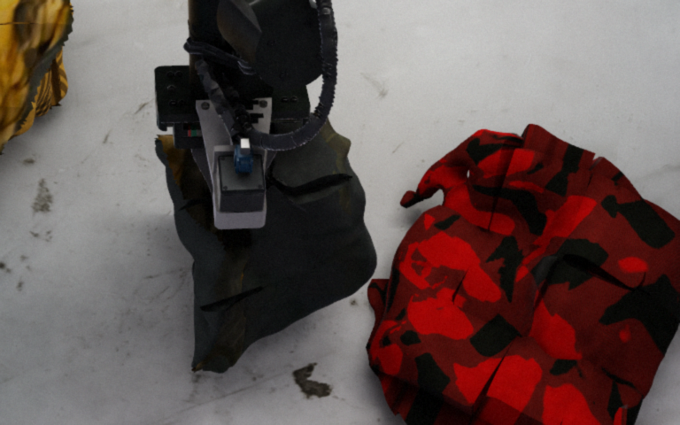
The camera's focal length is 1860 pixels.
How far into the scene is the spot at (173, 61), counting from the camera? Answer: approximately 1.50 m
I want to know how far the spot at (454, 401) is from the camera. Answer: approximately 1.38 m
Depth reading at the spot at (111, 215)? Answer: approximately 1.46 m
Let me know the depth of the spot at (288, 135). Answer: approximately 1.13 m
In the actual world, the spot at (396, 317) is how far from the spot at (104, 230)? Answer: approximately 0.24 m
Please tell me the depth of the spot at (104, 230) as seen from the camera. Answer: approximately 1.46 m
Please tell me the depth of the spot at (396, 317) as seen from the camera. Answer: approximately 1.42 m
